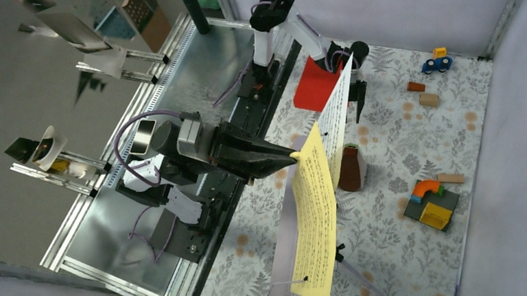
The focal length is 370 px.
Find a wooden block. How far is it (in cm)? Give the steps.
Location: (454, 180)
Edges: (437, 178), (463, 179)
Span in pixels = sqrt((463 - 437)^2 + (179 - 178)^2) = 26 px
True span: about 7.7 cm
Depth = focal length * true span / span in pixels = 370 * 7.7 / 26 = 109.6 cm
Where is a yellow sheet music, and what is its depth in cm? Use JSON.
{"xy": [314, 161], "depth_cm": 49.2}
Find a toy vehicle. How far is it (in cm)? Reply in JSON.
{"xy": [440, 64], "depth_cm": 130.6}
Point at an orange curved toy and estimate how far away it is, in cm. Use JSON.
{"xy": [423, 188], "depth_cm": 113.9}
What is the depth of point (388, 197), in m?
1.185
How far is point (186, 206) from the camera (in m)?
1.034
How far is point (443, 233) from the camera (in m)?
1.103
